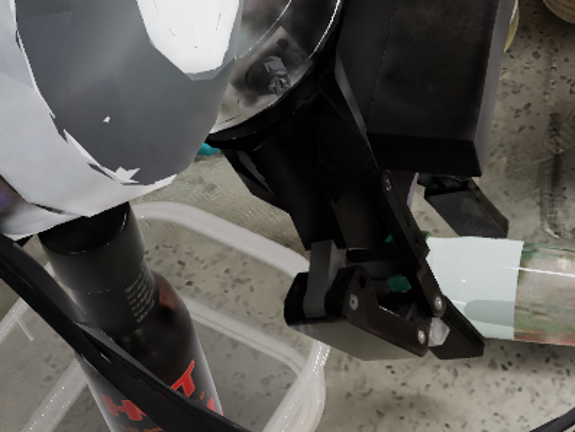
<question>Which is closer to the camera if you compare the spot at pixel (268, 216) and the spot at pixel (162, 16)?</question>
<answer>It looks like the spot at pixel (162, 16) is nearer.</answer>
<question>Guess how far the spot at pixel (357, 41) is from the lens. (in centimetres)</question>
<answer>Roughly 55.5 cm.</answer>
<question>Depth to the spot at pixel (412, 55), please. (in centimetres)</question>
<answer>Approximately 53.9 cm.</answer>
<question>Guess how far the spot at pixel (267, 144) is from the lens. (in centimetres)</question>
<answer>Looks like 59.2 cm.</answer>
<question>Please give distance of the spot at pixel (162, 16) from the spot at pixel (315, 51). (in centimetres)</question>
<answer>About 12.6 cm apart.</answer>
